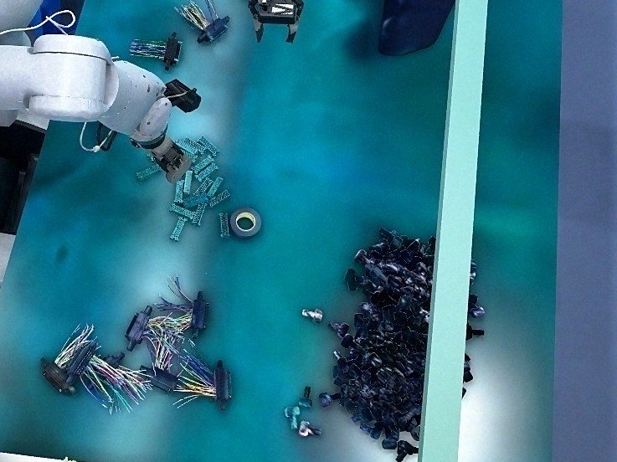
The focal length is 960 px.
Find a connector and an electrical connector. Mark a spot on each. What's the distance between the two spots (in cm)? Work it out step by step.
Connector: at (139, 323), depth ≈ 181.7 cm
Electrical connector: at (210, 33), depth ≈ 211.0 cm
Difference in the image plane ≈ 60.7 cm
Depth difference = 211.0 − 181.7 = 29.3 cm
Total distance = √(difference in the image plane² + depth difference²) = √(60.7² + 29.3²) = 67.4 cm
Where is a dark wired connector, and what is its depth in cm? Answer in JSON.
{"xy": [83, 355], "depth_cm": 176.6}
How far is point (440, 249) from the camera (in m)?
1.12
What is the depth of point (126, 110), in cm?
143.8
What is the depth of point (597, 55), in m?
3.06
